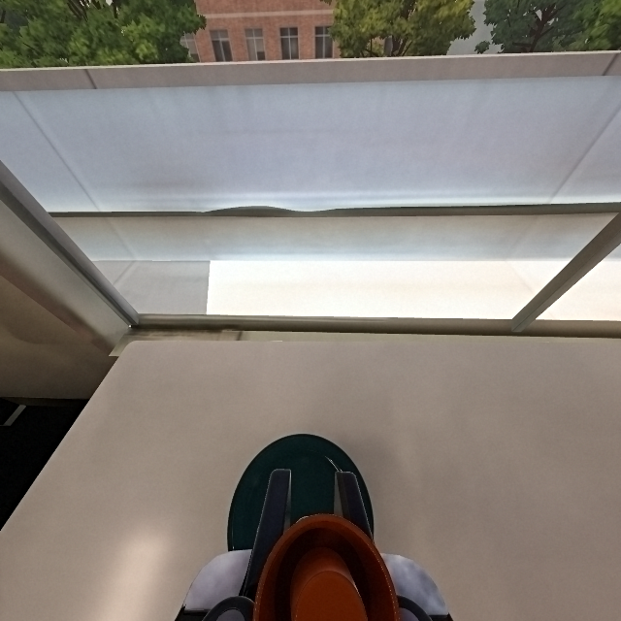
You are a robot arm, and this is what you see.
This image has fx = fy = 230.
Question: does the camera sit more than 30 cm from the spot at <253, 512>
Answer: no

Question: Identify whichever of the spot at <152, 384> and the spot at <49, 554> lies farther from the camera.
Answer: the spot at <152, 384>

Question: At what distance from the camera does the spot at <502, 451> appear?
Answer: 24.9 cm

